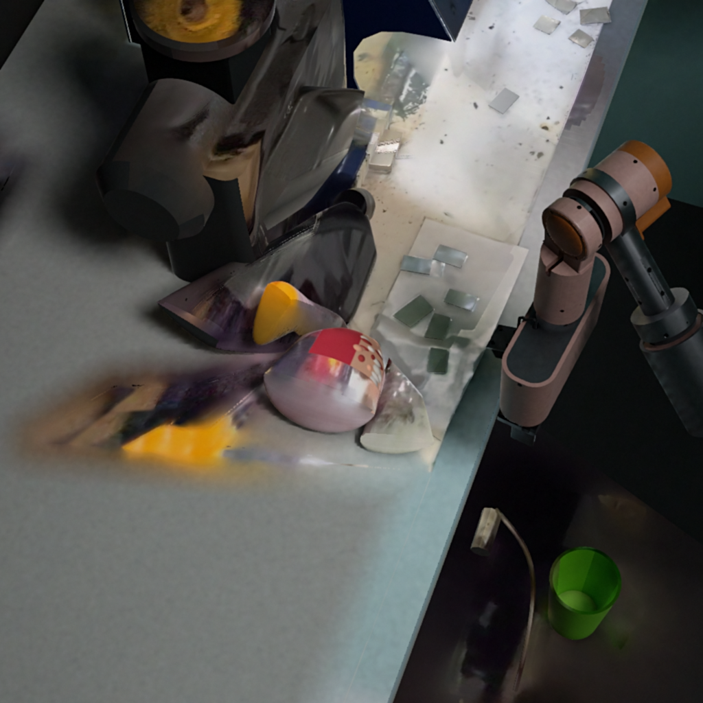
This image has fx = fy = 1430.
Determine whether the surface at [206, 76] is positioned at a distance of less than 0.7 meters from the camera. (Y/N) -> N.
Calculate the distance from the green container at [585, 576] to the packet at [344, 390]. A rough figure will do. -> 0.6 meters.
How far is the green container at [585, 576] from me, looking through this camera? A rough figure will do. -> 1.8 meters.
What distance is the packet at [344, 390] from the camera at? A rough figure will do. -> 1.4 meters.
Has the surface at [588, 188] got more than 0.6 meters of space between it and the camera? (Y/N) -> Y.
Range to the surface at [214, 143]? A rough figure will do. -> 1.4 meters.
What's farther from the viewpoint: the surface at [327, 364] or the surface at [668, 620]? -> The surface at [668, 620].
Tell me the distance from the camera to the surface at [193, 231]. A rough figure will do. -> 1.4 meters.
